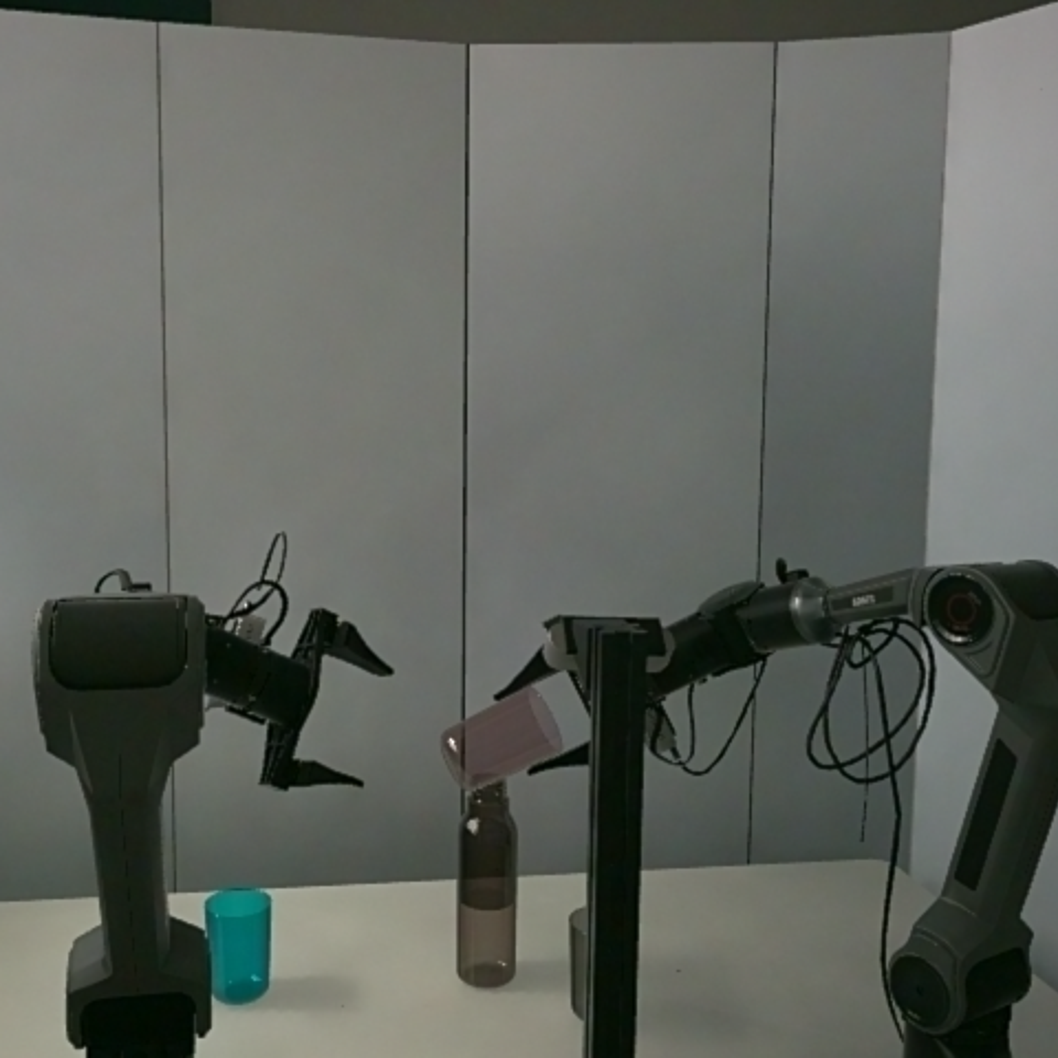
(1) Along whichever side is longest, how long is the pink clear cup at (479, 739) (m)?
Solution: 0.11
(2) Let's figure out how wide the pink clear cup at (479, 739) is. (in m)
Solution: 0.06
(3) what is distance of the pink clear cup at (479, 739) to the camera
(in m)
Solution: 1.06
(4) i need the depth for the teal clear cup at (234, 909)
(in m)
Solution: 1.23
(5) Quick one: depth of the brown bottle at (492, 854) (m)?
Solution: 1.20
